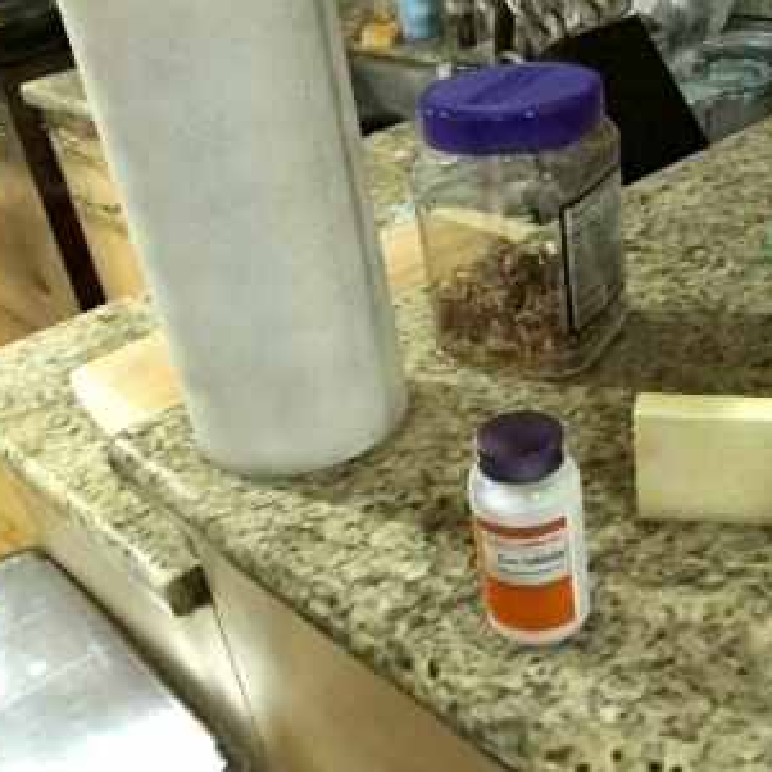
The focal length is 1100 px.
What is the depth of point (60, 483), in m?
0.90
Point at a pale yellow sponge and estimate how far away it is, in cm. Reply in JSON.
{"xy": [701, 465], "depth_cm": 56.0}
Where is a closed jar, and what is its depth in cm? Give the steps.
Pixel: (509, 250)
Endpoints: (513, 154), (544, 376)
Size in pixels = √((544 - 513)² + (376 - 154)²) = 224 px
True size ≈ 14.3 cm
Depth = focal length × true size / size in pixels = 1100 × 14.3 / 224 = 70.2 cm
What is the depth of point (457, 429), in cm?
68.8
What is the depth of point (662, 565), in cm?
55.8
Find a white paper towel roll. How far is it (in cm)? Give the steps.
Pixel: (309, 324)
Endpoints: (128, 225), (368, 177)
Size in pixels = √((368 - 128)² + (225 - 177)²) = 245 px
True size ≈ 13.5 cm
Depth = focal length × true size / size in pixels = 1100 × 13.5 / 245 = 60.6 cm
